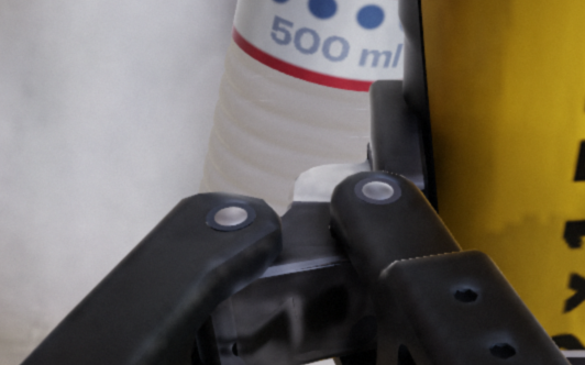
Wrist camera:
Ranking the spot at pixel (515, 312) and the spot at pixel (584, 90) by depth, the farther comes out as the spot at pixel (584, 90).
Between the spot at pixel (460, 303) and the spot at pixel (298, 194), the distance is 4.4 centimetres.
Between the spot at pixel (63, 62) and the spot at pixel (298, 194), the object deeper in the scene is the spot at pixel (63, 62).
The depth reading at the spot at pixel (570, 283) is 14.9 centimetres.
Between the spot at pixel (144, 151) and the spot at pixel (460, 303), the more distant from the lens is the spot at pixel (144, 151).
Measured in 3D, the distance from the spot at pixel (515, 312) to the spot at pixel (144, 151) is 30.8 centimetres.
